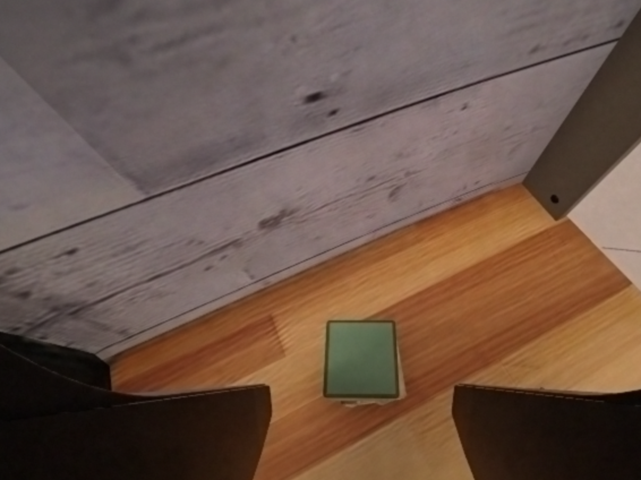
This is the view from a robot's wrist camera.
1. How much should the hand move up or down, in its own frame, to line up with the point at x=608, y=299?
3.4 centimeters down.
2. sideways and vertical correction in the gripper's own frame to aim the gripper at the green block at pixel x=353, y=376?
0.3 centimeters to the left, 1.1 centimeters down.
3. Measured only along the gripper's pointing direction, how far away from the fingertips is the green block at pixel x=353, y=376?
2.1 centimeters.
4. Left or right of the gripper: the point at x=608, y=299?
Right.
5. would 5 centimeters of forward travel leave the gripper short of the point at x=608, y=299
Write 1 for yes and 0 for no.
1
